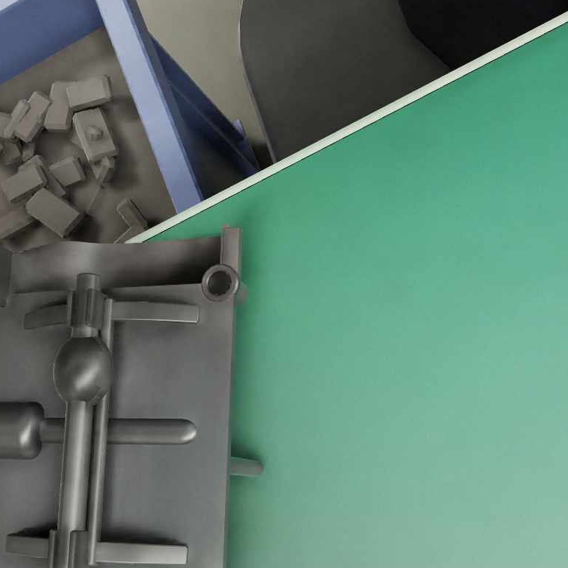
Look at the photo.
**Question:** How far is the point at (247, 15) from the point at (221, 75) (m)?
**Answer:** 0.299

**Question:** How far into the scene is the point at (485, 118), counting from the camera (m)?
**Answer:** 0.175

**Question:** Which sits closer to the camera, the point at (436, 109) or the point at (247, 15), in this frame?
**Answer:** point at (436, 109)

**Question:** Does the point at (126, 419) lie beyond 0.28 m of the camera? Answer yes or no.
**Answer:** No.

